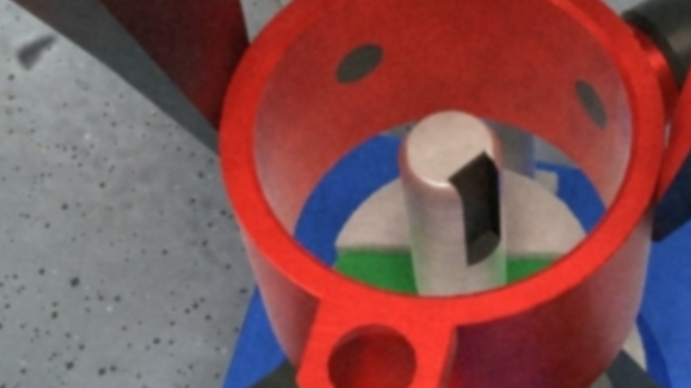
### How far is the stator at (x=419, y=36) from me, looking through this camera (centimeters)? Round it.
28 cm from the camera.

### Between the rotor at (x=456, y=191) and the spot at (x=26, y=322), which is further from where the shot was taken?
The spot at (x=26, y=322).

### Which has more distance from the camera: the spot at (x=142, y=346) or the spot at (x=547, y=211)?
The more distant is the spot at (x=142, y=346).

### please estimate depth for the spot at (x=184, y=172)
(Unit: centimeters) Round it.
The depth is 43 cm.

